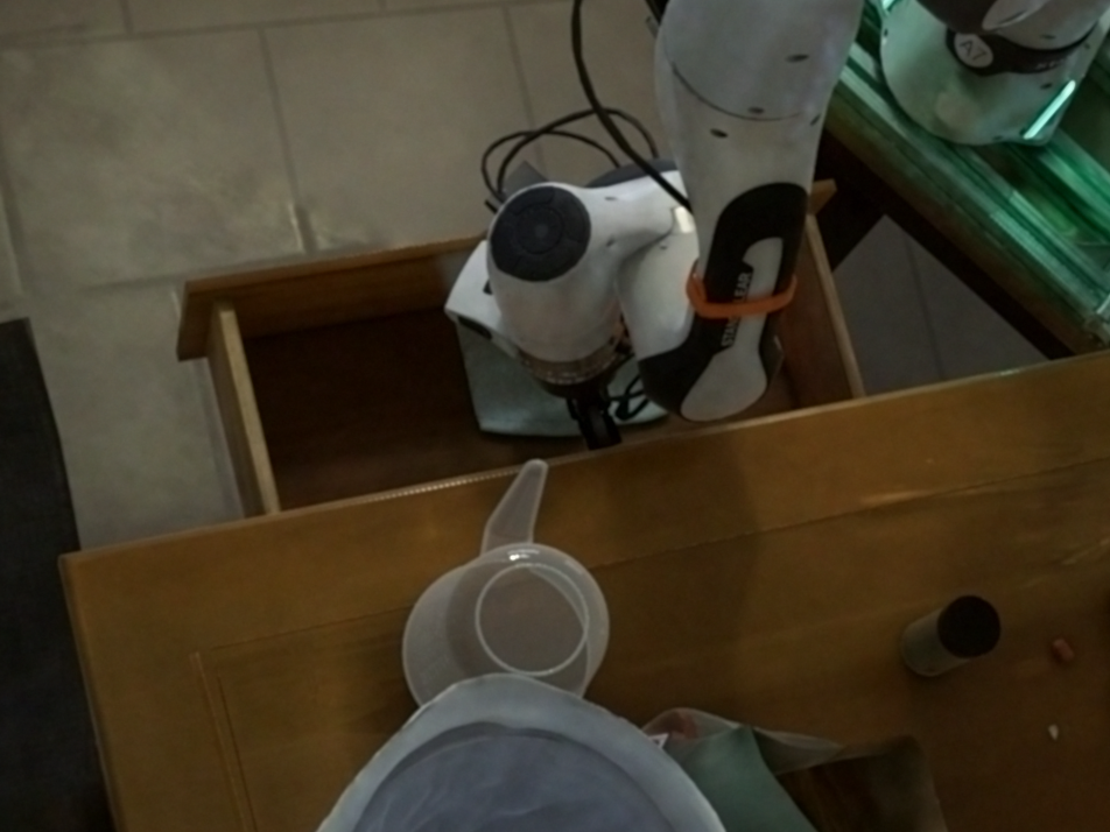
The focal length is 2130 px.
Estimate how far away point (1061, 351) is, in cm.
182.6
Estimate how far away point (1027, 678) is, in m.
1.583
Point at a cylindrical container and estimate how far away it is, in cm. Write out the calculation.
Pixel: (939, 660)
Edge pixels: (917, 621), (943, 671)
Apparent size = sqrt((943 - 917)**2 + (671 - 621)**2) = 56 px
True size ~ 4.1 cm
Distance from the camera = focal length * true size / apparent size = 2130 * 4.1 / 56 = 155.9 cm
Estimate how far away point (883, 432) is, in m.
1.595
